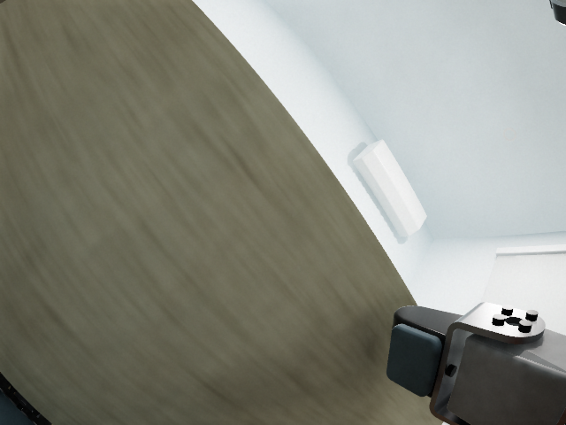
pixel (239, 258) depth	0.075 meters
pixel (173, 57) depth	0.071 meters
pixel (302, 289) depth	0.083 meters
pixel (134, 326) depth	0.060 meters
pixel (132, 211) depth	0.063 meters
